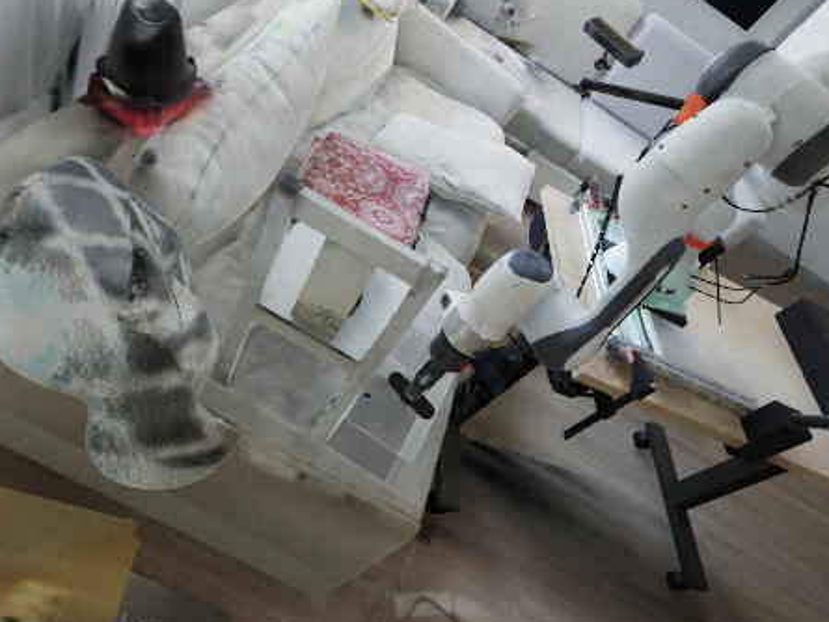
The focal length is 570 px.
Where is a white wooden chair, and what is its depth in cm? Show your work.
Location: (328, 276)
Endpoints: (248, 275), (387, 356)
Size in pixels = √((387 − 248)² + (356 − 275)²) = 161 px
True size ≈ 26.4 cm
Distance = focal length × true size ÷ size in pixels = 570 × 26.4 ÷ 161 = 93.5 cm
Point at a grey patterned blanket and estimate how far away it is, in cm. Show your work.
Location: (19, 267)
Endpoints: (2, 199), (230, 453)
Size in pixels = √((230 − 2)² + (453 − 199)²) = 341 px
True size ≈ 43.6 cm
Distance = focal length × true size ÷ size in pixels = 570 × 43.6 ÷ 341 = 72.9 cm
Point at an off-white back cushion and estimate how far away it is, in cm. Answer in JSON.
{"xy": [203, 161], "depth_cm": 95.0}
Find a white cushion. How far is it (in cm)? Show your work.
Location: (490, 187)
Endpoints: (374, 139), (529, 189)
Size in pixels = √((529 − 374)² + (189 − 139)²) = 163 px
True size ≈ 52.6 cm
Distance = focal length × true size ÷ size in pixels = 570 × 52.6 ÷ 163 = 183.9 cm
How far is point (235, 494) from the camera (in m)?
1.04
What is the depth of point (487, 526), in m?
1.74
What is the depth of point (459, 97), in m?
2.38
